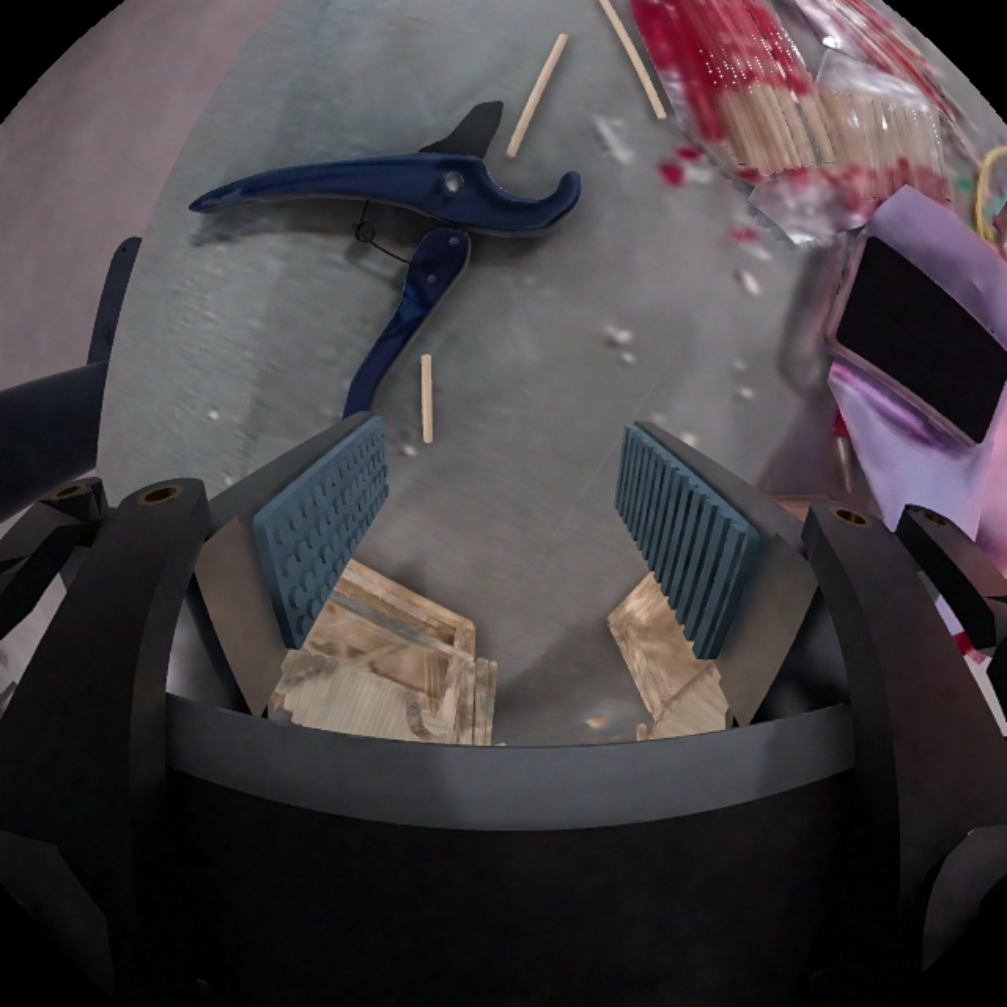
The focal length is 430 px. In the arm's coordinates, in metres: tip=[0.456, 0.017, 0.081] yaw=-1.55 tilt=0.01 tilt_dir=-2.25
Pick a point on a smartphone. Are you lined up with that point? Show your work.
Smartphone: pixel (962, 362)
Spot straight below the gripper: (501, 391)
Error right in the picture ≈ 0.297 m
Error up in the picture ≈ 0.066 m
Picture right, in the arm's axes = (cos(yaw), sin(yaw)) = (cos(-1.55), sin(-1.55)) = (0.021, -1.000)
Picture up, in the arm's axes = (-sin(yaw), cos(yaw)) = (1.000, 0.021)
Move = error right * picture right + error up * picture up = 0.297 * (0.021, -1.000) + 0.066 * (1.000, 0.021) = (0.072, -0.296) m
Goal = tip + move = (0.456, 0.017) + (0.072, -0.296) = (0.528, -0.279) m
Distance to move = sqrt(0.072^2 + (-0.296)^2) = 0.305 m
Lined up (within 0.02 m)? 0.305 >= 0.02, so no
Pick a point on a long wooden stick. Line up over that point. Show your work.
Long wooden stick: pixel (655, 99)
Spot straight below the gripper: (501, 391)
Error right in the picture ≈ 0.070 m
Error up in the picture ≈ 0.165 m
Picture right, in the arm's axes = (cos(yaw), sin(yaw)) = (cos(-1.55), sin(-1.55)) = (0.021, -1.000)
Picture up, in the arm's axes = (-sin(yaw), cos(yaw)) = (1.000, 0.021)
Move = error right * picture right + error up * picture up = 0.070 * (0.021, -1.000) + 0.165 * (1.000, 0.021) = (0.166, -0.067) m
Goal = tip + move = (0.456, 0.017) + (0.166, -0.067) = (0.622, -0.050) m
Distance to move = sqrt(0.166^2 + (-0.067)^2) = 0.179 m
Lined up before the move (within 0.02 m)? 0.179 >= 0.02, so no
